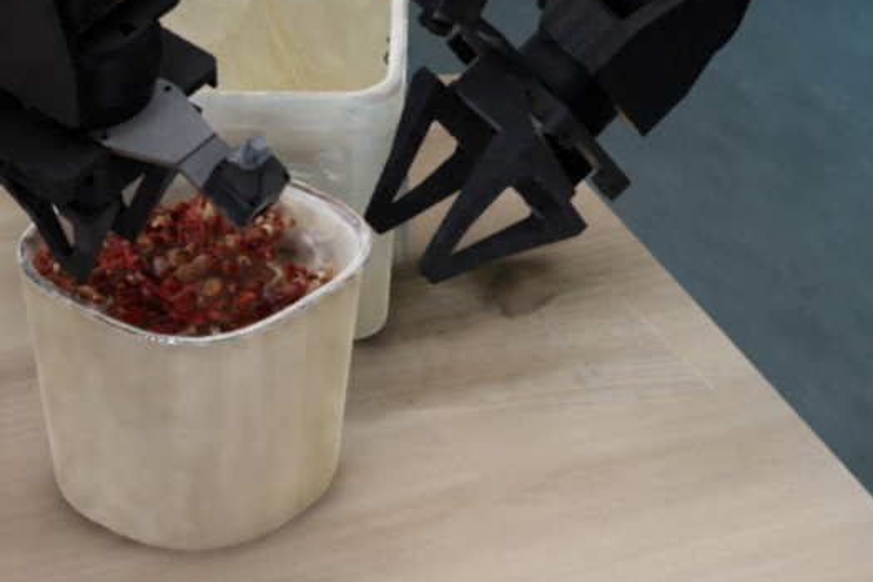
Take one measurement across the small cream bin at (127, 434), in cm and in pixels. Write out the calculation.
Actual span ≈ 14.1 cm
Opposite edges: (43, 408), (343, 410)
Span in pixels = √((343 − 43)² + (410 − 408)²) = 300 px
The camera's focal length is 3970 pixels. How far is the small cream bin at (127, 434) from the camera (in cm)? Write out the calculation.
Depth = focal length × actual span ÷ span in pixels = 3970 × 14.1 ÷ 300 = 186.6 cm
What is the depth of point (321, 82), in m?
2.082
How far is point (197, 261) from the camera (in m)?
1.819
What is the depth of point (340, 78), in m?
2.081
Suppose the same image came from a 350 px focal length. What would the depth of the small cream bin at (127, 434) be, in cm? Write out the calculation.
Depth = focal length × actual span ÷ span in pixels = 350 × 14.1 ÷ 300 = 16.4 cm
